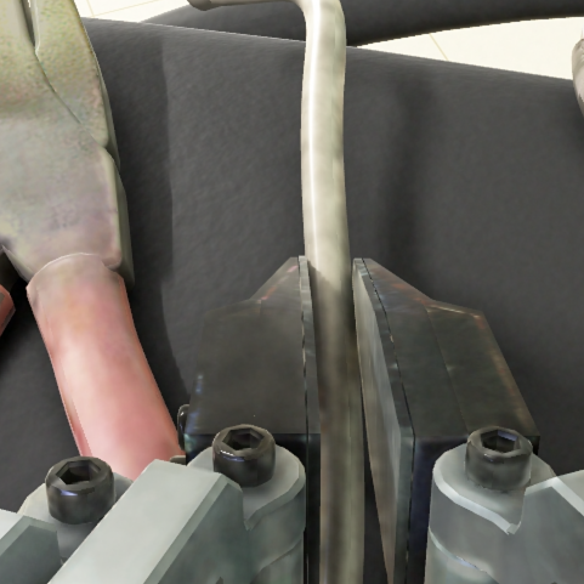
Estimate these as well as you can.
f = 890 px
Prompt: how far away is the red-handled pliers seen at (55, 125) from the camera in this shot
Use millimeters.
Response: 163 millimeters

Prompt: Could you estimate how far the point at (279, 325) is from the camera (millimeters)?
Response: 100 millimeters

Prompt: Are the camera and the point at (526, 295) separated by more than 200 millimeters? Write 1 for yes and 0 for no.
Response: 0

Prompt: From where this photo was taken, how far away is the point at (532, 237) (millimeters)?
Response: 168 millimeters

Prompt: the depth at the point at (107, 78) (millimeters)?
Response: 197 millimeters

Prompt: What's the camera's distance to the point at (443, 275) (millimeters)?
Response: 163 millimeters

